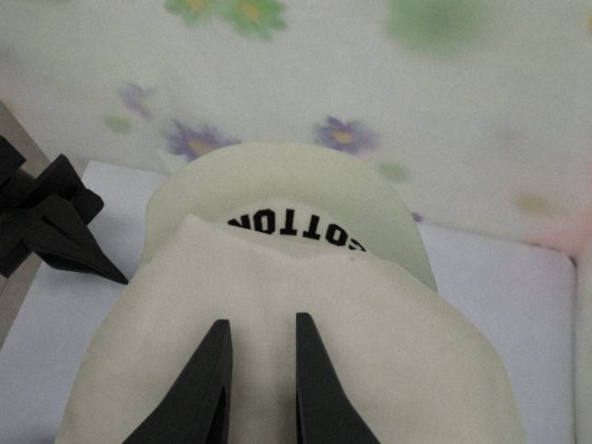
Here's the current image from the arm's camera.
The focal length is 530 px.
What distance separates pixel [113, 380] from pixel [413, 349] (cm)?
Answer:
About 8.2 cm, straight-line.
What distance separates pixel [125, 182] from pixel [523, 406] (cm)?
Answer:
About 50.7 cm, straight-line.
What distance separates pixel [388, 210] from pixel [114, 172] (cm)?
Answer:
About 45.7 cm, straight-line.
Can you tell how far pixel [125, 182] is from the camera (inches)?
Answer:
Estimated at 25.5 in.
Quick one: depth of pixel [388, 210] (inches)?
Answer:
11.6 in or so.
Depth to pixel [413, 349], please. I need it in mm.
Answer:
It's about 146 mm away.
